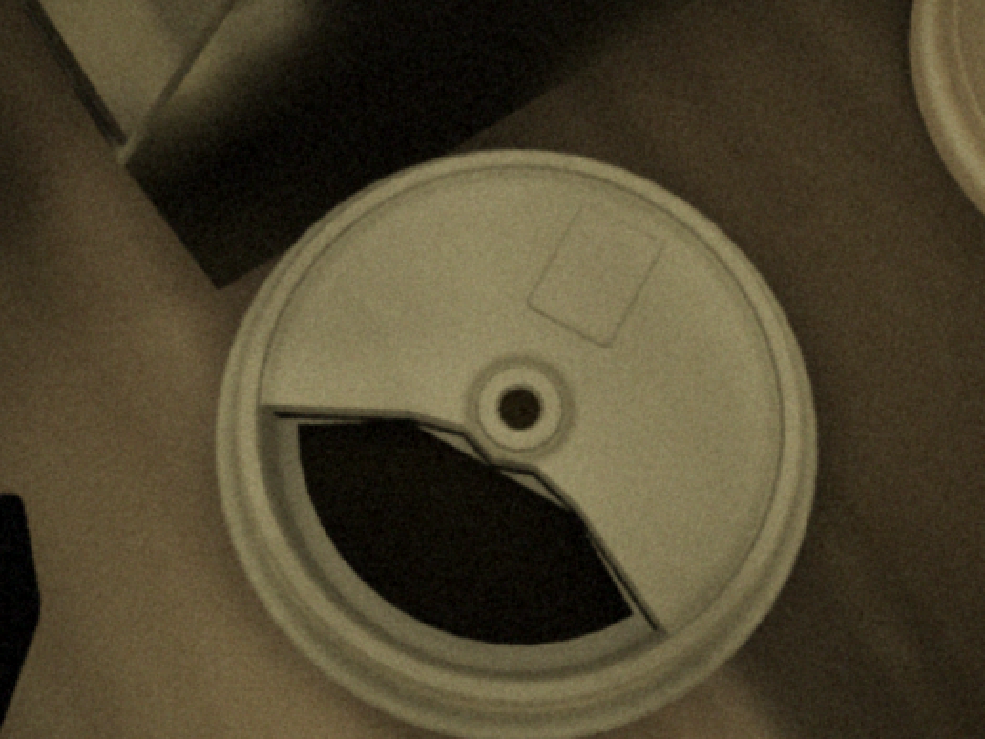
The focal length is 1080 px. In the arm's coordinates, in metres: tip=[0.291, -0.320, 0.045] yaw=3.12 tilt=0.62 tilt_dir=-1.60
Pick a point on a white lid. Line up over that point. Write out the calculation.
White lid: at (518, 312)
Going straight down, the gripper lands at: (509, 576)
Offset right in the image ≈ 0.001 m
Offset up in the image ≈ 0.038 m
Image right, in the arm's axes = (cos(yaw), sin(yaw)) = (cos(3.12), sin(3.12)) = (-1.000, 0.022)
Image up, in the arm's axes = (-sin(yaw), cos(yaw)) = (-0.022, -1.000)
Move = offset right × image right + offset up × image up = 0.001 × (-1.000, 0.022) + 0.038 × (-0.022, -1.000) = (-0.002, -0.038) m
Target = tip + move = (0.291, -0.320) + (-0.002, -0.038) = (0.289, -0.358) m
Length of the move = √((-0.002)² + (-0.038)²) = 0.038 m
Lined up already (within 0.02 m)? 0.038 ≥ 0.02, so no
